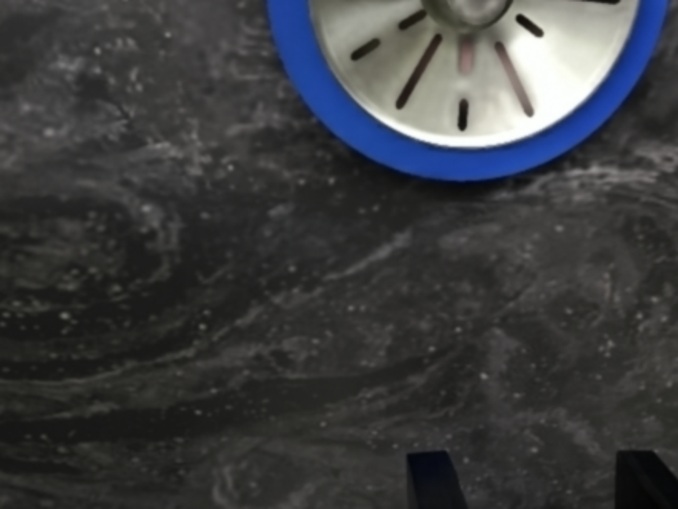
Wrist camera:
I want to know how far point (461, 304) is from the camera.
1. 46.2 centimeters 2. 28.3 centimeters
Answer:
2
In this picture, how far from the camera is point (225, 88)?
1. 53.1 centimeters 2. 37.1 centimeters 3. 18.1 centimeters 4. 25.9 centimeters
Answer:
4
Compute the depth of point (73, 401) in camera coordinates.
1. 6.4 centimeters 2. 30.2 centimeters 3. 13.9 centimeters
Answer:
2
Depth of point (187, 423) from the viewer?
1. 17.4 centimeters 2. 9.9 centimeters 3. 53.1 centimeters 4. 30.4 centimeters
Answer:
4
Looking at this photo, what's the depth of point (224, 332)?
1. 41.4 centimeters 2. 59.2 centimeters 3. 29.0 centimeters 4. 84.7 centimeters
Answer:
3
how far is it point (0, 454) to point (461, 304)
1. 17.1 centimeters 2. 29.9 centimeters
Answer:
1
